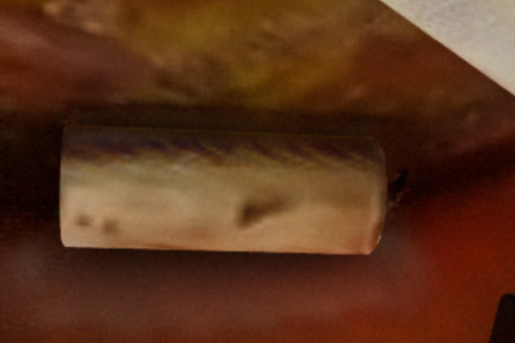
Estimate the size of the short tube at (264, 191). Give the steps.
True size ≈ 5.7 cm
Edge pixels: (60, 185), (387, 196)
Apparent size = √((387 − 60)² + (196 − 185)²) = 327 px
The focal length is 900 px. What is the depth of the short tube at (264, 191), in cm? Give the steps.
Depth = focal length × true size / apparent size = 900 × 5.7 / 327 = 15.7 cm
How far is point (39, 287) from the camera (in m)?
0.18
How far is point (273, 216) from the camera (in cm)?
15.9
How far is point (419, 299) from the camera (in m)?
0.18
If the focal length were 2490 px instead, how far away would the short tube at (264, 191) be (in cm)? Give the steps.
Depth = focal length × true size / apparent size = 2490 × 5.7 / 327 = 43.4 cm
